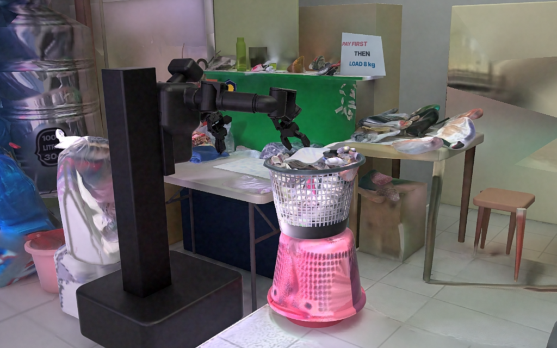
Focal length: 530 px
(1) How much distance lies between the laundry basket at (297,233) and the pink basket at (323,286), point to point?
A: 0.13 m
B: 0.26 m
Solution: B
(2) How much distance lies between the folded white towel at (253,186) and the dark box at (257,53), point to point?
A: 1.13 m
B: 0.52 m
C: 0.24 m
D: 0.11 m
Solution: A
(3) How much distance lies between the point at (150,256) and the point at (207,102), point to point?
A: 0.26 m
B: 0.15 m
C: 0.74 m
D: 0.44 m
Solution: C
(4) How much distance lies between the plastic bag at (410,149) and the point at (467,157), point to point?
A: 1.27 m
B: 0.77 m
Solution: B
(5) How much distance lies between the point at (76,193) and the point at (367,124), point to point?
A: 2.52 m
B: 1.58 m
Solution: B
